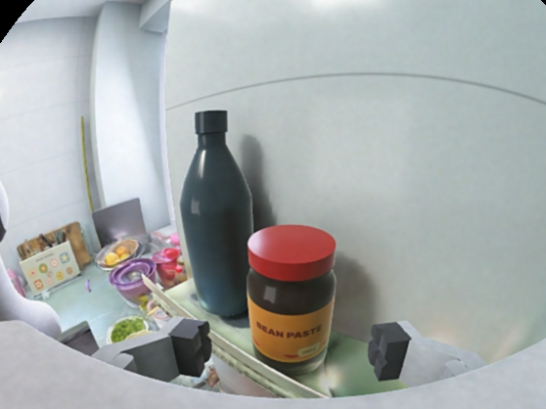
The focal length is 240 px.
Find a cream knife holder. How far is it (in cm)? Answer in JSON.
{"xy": [56, 270], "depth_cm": 85.6}
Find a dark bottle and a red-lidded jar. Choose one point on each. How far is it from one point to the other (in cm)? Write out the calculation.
Dark bottle: at (206, 182), depth: about 18.3 cm
Red-lidded jar: at (289, 292), depth: about 13.6 cm
Offset across the image: about 10.1 cm
Depth offset = 18.3 - 13.6 = 4.7 cm
Total distance = sqrt(offset across the image^2 + depth offset^2) = sqrt(10.1^2 + 4.7^2) = 11.1 cm
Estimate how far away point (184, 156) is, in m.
0.290
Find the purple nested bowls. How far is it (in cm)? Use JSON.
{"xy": [131, 291], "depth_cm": 78.6}
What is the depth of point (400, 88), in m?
0.129
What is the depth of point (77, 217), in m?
1.042
